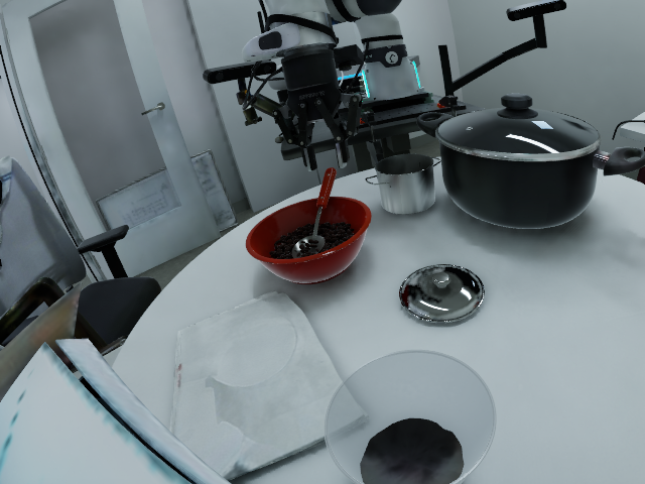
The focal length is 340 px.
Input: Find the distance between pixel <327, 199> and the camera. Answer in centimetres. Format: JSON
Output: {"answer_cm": 46.6}
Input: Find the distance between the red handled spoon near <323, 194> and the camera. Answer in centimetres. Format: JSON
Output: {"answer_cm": 47.1}
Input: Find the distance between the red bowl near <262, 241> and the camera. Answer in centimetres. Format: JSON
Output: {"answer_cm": 45.0}
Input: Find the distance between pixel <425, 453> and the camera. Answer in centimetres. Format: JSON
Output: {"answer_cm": 18.4}
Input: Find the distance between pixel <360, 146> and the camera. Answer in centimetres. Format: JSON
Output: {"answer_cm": 164.3}
